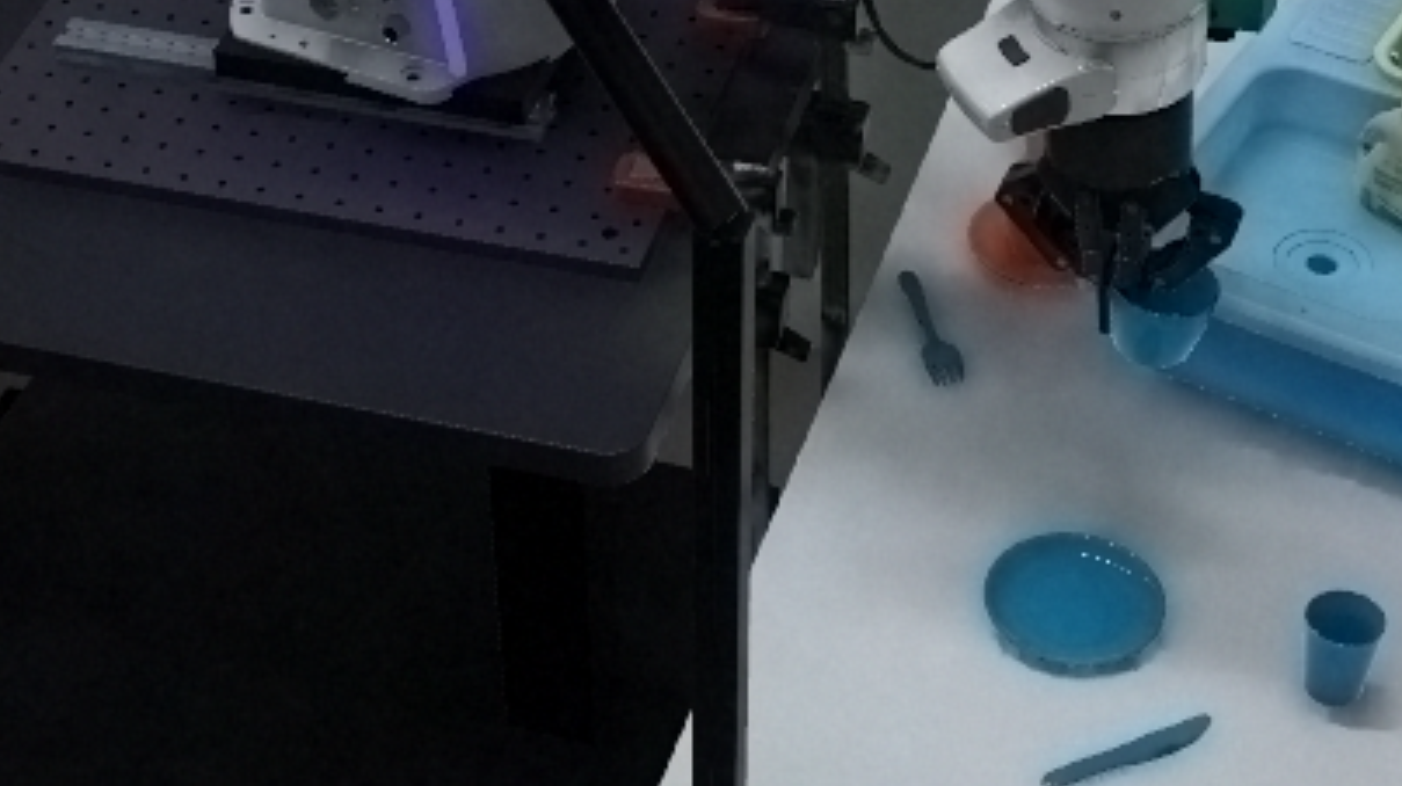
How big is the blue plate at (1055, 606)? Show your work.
Real size ≈ 9.8 cm
Edge pixels: (985, 599), (1165, 599)
Apparent size = 1165 - 985 = 180 px
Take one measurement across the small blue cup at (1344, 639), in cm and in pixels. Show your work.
Real size ≈ 6.0 cm
Edge pixels: (1344, 592), (1344, 705)
Apparent size = 705 - 592 = 113 px
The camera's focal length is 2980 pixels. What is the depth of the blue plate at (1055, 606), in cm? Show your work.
Distance from the camera = focal length * real size / apparent size = 2980 * 9.8 / 180 = 162.2 cm
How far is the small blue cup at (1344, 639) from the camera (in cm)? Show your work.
Distance from the camera = focal length * real size / apparent size = 2980 * 6.0 / 113 = 158.2 cm
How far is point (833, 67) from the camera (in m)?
1.882
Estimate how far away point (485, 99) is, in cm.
178.3
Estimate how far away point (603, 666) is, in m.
2.188
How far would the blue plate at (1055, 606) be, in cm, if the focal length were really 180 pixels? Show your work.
Distance from the camera = focal length * real size / apparent size = 180 * 9.8 / 180 = 9.8 cm
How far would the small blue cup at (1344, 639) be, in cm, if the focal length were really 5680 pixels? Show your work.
Distance from the camera = focal length * real size / apparent size = 5680 * 6.0 / 113 = 301.6 cm
